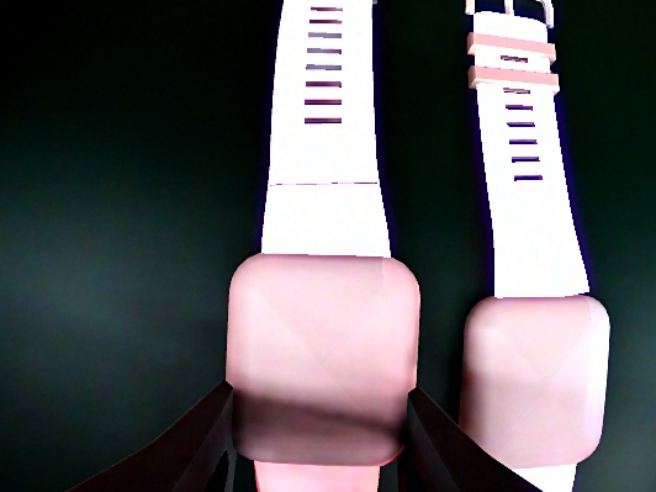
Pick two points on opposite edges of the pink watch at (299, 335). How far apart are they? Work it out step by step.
Actual size ≈ 3.7 cm
Edge pixels: (228, 332), (417, 340)
Size in pixels = √((417 − 228)² + (340 − 332)²) = 189 px
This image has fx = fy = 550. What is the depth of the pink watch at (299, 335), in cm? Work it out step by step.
Depth = focal length × actual size ÷ size in pixels = 550 × 3.7 ÷ 189 = 10.8 cm
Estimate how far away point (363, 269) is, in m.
0.104
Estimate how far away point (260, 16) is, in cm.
14.2
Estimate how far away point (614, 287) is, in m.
0.128
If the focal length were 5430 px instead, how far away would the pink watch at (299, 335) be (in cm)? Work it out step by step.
Depth = focal length × actual size ÷ size in pixels = 5430 × 3.7 ÷ 189 = 106.3 cm
